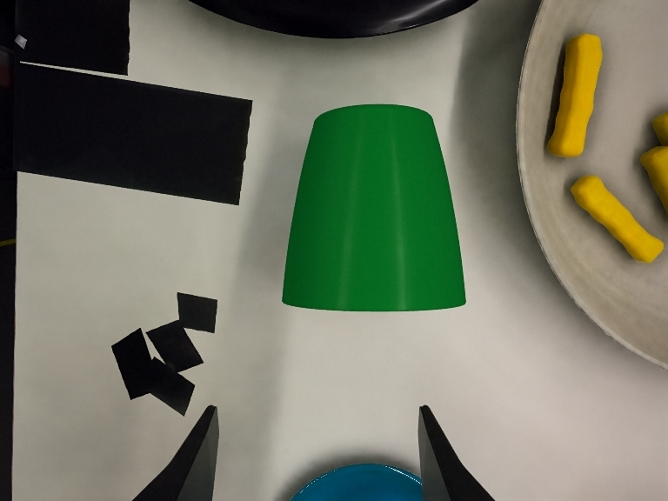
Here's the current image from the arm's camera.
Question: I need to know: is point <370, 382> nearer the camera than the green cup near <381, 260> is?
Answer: Nope.

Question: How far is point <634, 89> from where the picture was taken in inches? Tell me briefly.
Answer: Looks like 9.5 inches.

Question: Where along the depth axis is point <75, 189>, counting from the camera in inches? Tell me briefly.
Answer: 9.7 inches.

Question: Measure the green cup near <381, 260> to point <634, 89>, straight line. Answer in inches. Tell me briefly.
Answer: I get 6.3 inches.

